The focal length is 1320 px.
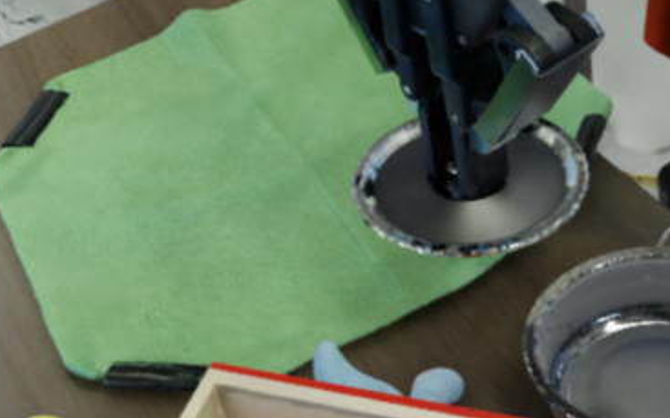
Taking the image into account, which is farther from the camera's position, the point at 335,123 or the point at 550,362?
the point at 335,123

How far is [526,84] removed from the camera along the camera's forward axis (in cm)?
46.0

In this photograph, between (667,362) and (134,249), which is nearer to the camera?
(667,362)

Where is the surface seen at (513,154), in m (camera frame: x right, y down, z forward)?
(0.076, -0.023, 0.568)

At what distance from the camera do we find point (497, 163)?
54.4 centimetres

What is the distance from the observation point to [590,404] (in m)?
0.530

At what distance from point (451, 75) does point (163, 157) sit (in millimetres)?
245

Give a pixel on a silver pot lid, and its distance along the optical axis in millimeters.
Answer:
(397, 168), 573 millimeters

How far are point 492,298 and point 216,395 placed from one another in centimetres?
17.8

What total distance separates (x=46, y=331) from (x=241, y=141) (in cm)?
15.1

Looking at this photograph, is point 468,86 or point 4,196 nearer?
point 468,86

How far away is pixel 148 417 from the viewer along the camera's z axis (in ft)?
1.861

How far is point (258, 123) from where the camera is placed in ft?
2.315

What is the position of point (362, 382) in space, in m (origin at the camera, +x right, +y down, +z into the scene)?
(0.010, 0.067, 0.513)

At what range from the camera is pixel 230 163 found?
26.85 inches

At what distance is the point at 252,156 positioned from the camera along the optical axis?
0.685 m

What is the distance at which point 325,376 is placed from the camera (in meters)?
0.513

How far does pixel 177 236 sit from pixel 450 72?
0.668 ft
